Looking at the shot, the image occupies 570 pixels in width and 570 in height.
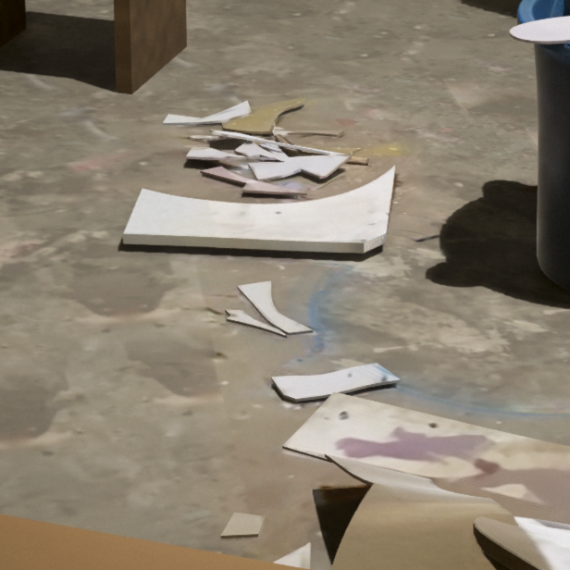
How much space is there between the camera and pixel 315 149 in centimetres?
276.5

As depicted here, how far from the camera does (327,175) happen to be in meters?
2.70

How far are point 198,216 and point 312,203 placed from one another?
13.2 cm

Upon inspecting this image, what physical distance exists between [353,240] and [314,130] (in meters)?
0.38

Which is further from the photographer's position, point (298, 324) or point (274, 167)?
point (274, 167)

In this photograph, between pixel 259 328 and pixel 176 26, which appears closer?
pixel 259 328

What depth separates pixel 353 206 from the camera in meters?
2.58

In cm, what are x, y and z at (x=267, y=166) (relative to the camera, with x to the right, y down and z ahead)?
(-2.0, -14.0, 273.6)

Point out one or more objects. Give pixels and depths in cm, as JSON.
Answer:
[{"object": "white fan blades", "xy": [530, 32], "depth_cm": 231.7}, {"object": "pink offcut", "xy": [267, 187], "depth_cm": 267.1}, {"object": "olive offcut", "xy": [254, 123], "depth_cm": 286.5}, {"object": "white strip", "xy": [343, 379], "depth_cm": 223.5}, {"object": "thin offcut", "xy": [251, 322], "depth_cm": 235.9}, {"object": "broad offcut", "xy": [285, 166], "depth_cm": 273.1}]

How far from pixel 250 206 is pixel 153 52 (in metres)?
0.52

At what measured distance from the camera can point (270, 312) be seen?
2382 millimetres

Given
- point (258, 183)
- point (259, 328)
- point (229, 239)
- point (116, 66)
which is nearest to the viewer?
point (259, 328)

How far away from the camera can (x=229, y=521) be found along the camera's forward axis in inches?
78.72

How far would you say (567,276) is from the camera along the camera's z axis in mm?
2431

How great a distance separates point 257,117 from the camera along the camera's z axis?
113.62 inches

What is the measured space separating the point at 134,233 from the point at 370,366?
38.4cm

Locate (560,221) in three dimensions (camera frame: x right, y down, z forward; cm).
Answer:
(28.7, -6.6, 241.7)

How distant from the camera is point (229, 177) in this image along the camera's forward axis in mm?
2704
